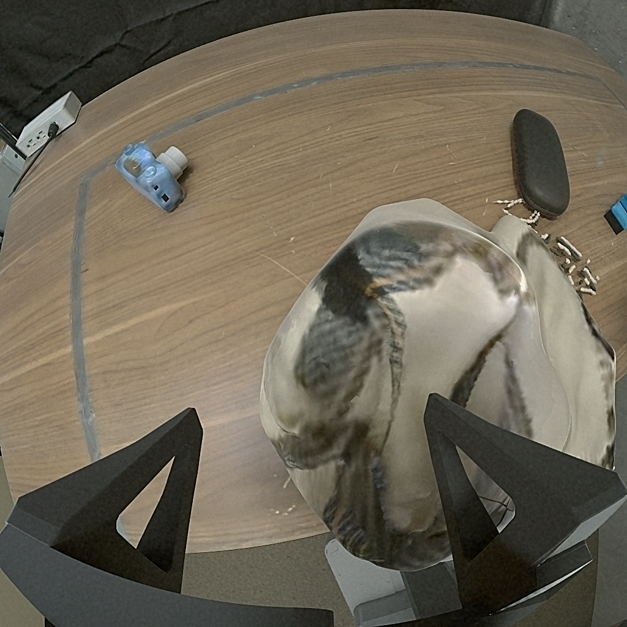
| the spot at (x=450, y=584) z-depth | 46 cm |
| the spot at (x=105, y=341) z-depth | 25 cm |
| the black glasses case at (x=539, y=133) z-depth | 24 cm |
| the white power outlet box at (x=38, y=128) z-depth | 33 cm |
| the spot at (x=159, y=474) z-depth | 22 cm |
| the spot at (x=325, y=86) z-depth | 31 cm |
